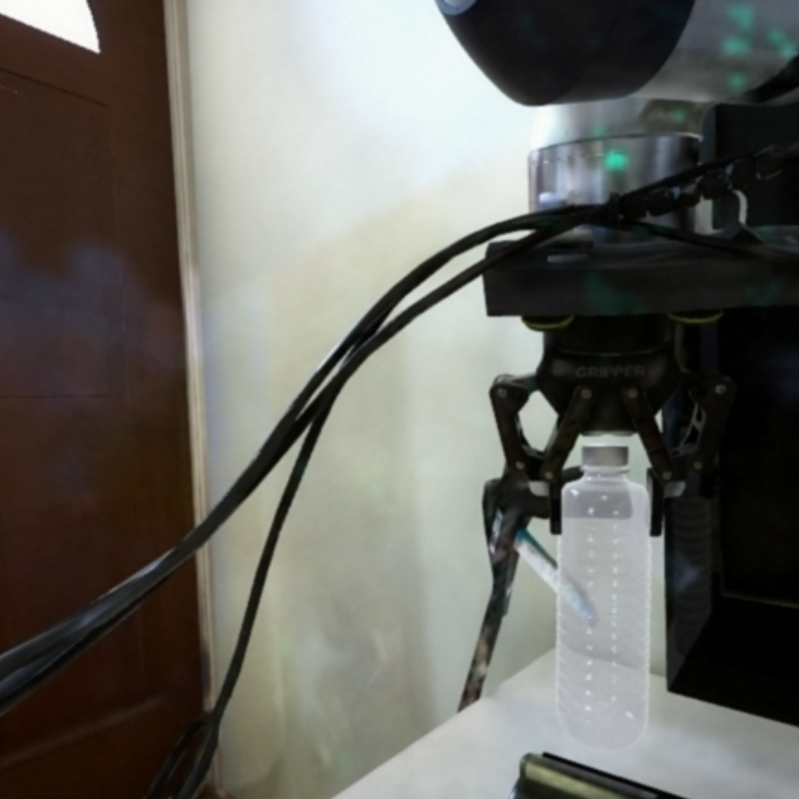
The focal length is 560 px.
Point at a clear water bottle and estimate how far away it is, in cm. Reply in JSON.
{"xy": [604, 557], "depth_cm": 34.1}
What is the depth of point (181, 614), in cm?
125.9
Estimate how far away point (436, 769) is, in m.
0.417
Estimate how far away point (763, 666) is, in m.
0.388
